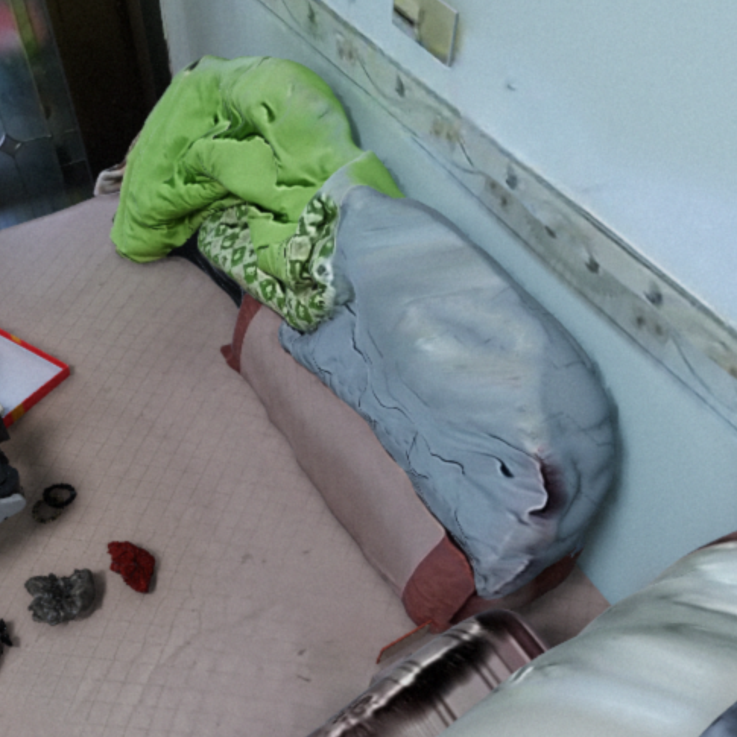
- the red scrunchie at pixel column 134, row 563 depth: 1.38 meters
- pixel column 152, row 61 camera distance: 2.37 meters
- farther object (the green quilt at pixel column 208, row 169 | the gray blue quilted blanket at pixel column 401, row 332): the green quilt
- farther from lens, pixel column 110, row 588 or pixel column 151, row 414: pixel column 151, row 414
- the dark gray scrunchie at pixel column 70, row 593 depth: 1.33 meters
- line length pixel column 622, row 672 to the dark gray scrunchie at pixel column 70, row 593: 0.95 meters
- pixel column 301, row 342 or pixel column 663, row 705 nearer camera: pixel column 663, row 705
